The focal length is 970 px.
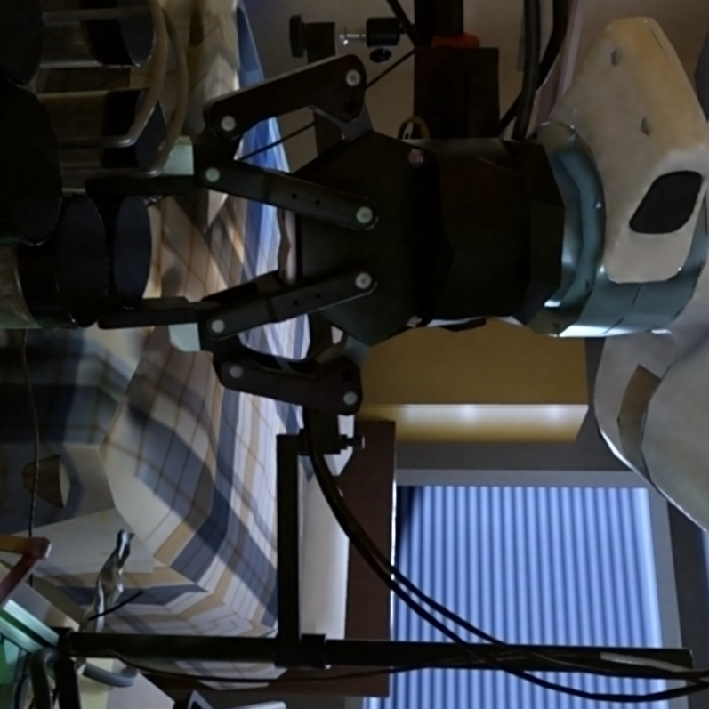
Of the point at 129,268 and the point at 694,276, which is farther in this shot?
the point at 694,276

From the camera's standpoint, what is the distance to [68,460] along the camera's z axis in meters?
1.61

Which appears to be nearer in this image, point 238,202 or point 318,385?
point 318,385

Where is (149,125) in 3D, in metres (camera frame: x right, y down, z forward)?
(-0.081, -0.090, 0.380)

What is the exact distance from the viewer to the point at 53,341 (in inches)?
65.83

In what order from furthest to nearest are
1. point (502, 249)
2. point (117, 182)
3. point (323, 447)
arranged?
point (323, 447), point (502, 249), point (117, 182)

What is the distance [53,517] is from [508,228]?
1.42 metres

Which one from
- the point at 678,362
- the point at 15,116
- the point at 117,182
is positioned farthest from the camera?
the point at 678,362

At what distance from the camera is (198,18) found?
6.875 ft

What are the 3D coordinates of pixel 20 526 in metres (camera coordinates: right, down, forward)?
(-0.568, 0.291, 1.620)

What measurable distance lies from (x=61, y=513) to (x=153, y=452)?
0.655ft

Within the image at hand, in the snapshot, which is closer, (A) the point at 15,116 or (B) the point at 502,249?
(A) the point at 15,116

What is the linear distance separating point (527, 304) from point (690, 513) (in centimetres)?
11.8

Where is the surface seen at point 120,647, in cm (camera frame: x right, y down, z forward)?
(-26.9, 33.6, 109.9)

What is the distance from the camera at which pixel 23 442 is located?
160.1cm

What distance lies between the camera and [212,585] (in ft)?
7.25

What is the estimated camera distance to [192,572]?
2.05m

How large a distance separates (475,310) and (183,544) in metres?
1.66

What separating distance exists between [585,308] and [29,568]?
749 mm

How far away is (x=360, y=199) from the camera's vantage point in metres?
0.36

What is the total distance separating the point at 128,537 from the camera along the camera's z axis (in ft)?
4.39

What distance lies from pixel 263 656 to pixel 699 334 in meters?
0.79

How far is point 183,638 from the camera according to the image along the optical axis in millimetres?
1099
